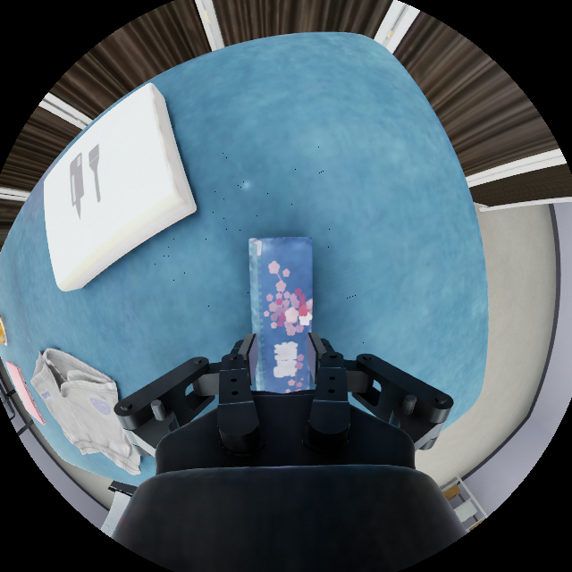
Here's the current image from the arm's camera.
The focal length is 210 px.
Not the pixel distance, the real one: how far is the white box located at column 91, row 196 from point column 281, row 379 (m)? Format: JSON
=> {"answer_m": 0.259}
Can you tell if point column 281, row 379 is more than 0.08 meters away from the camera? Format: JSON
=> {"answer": true}
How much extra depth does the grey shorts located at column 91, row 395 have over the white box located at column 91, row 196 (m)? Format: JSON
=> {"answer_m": 0.070}
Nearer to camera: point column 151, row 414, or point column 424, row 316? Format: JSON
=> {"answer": "point column 151, row 414"}
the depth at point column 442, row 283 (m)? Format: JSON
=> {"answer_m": 0.207}
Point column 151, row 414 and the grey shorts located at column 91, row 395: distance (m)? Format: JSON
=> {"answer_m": 0.321}
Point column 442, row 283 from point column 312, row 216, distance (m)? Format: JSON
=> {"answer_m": 0.176}
